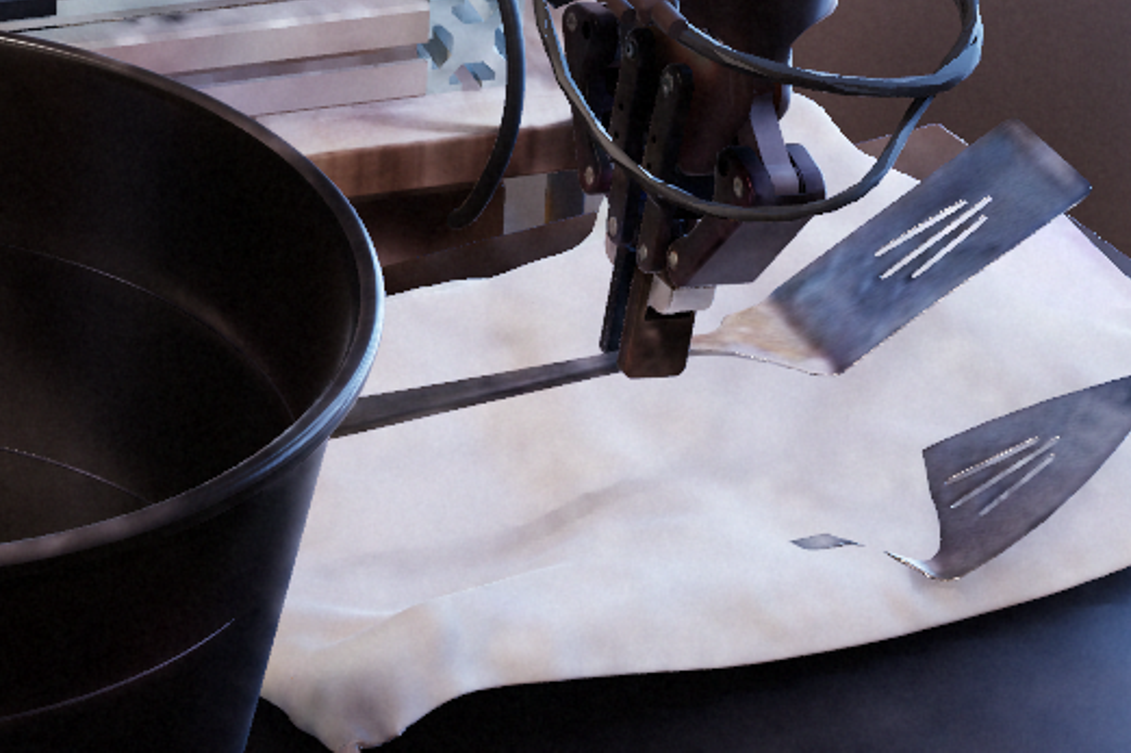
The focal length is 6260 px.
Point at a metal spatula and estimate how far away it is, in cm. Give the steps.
Position in the image: (825, 302)
Endpoints: (757, 361), (1058, 154)
Size in the image = √((1058 − 757)² + (361 − 154)²) = 365 px
Actual size ≈ 11.6 cm
Distance from the camera = focal length × actual size ÷ size in the image = 6260 × 11.6 ÷ 365 = 198.9 cm
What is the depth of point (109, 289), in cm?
165.7
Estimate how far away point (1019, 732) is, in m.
1.892
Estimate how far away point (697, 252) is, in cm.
186.1
